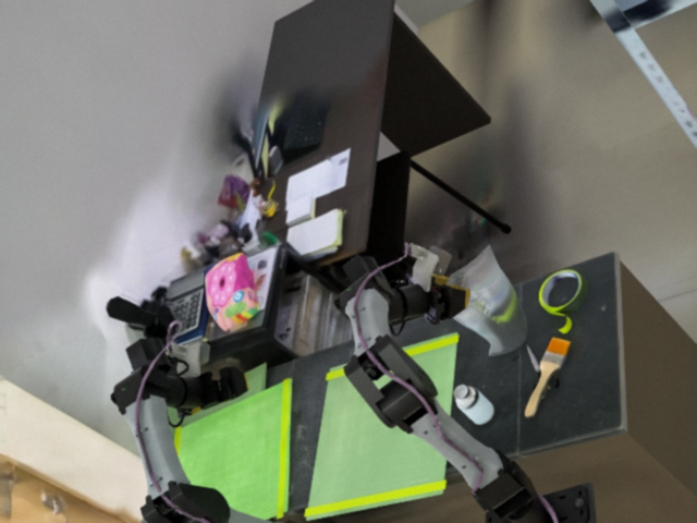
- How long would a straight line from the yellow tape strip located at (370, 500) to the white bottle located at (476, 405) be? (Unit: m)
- The distance of the yellow tape strip located at (370, 500) from the white bottle located at (476, 405) is about 0.30m.
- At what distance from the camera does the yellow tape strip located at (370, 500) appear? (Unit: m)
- From the viewpoint of this photo, the yellow tape strip located at (370, 500) is 2.37m away.
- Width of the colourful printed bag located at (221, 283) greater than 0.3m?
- no
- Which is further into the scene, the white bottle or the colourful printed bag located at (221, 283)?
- Of the pair the white bottle and the colourful printed bag located at (221, 283), the one farther out is the colourful printed bag.
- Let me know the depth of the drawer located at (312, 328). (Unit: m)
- The drawer located at (312, 328) has a depth from the camera of 2.96m.
